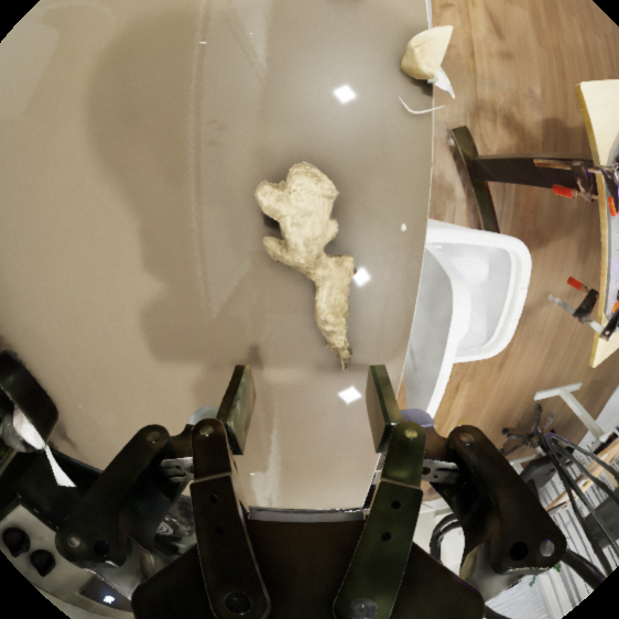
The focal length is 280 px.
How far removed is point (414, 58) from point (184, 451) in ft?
0.66

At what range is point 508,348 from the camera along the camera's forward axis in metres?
1.28

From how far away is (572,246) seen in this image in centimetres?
100.9

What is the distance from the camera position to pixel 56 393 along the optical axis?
0.746ft

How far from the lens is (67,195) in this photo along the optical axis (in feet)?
0.45

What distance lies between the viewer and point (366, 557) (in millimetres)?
43

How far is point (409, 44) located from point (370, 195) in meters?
0.09

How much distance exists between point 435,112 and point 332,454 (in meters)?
1.16

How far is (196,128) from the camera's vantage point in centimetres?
12.5

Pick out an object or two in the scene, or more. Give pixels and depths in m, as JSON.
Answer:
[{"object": "tan ginger root", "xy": [304, 238], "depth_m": 0.131}]

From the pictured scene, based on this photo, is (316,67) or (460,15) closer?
(316,67)

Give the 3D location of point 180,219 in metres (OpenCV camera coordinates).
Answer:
(-0.078, -0.053, 0.148)

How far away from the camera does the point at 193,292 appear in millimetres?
169

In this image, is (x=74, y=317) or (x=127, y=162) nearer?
(x=127, y=162)

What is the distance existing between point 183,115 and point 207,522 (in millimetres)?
183

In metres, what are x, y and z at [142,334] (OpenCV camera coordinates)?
(-0.125, 0.020, 0.184)

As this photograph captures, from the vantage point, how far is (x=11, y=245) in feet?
0.49

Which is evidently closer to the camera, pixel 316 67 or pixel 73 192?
pixel 316 67
